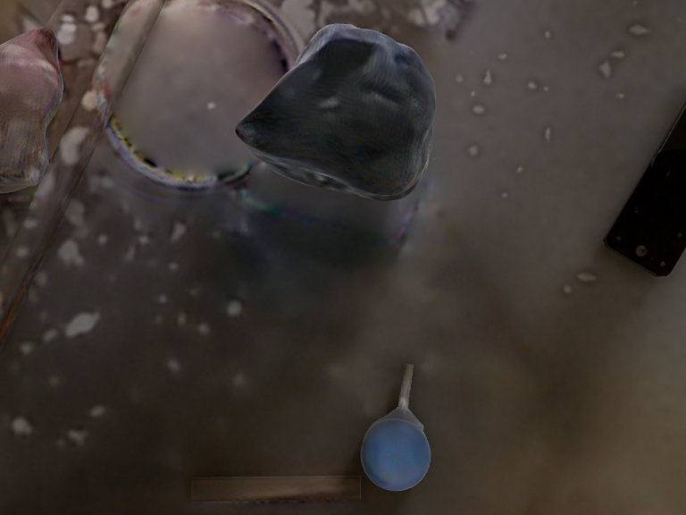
Who's closer to the camera, the black bag near (320, 135) or the wooden strip near (214, 486)? The black bag.
Tell me: the long brownish pole near (107, 97) or pixel (293, 84), which is nearer the camera? Pixel (293, 84).
How far back from the lens is pixel (372, 113)? 60.1cm.
Pixel (323, 108) — depth? 60.2cm.
What's the distance to pixel (402, 427) from the camera position? 73.8cm.
What's the distance from my viewpoint to pixel (31, 69)? 76.9cm.
